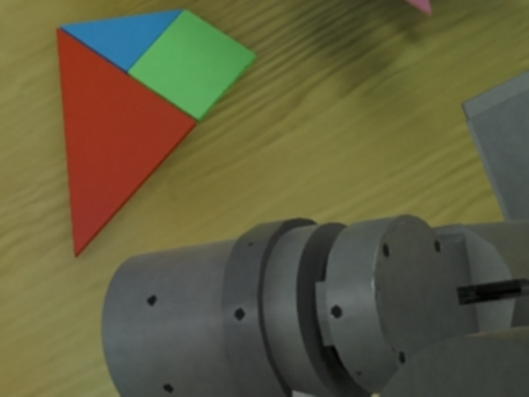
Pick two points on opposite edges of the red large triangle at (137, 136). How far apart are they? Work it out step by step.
Actual span ≈ 5.6 cm
Edge pixels: (66, 142), (189, 133)
Span in pixels = sqrt((189 - 66)^2 + (142 - 133)^2) = 123 px
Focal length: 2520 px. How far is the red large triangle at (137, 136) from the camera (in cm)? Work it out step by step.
Depth = focal length * actual span / span in pixels = 2520 * 5.6 / 123 = 114.7 cm
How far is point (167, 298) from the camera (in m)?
0.752
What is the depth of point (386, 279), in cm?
71.5
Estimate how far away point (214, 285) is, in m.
0.743
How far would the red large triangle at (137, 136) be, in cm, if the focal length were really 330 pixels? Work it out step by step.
Depth = focal length * actual span / span in pixels = 330 * 5.6 / 123 = 15.0 cm
